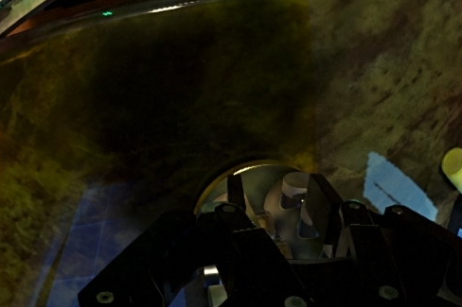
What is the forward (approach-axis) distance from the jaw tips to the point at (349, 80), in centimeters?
about 25.2 cm
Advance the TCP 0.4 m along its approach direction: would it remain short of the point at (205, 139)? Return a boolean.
false
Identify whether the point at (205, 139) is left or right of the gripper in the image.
left
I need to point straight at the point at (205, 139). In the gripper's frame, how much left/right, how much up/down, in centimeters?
4.2 cm to the left / 3.4 cm down
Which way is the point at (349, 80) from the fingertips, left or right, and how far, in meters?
0.150 m to the right
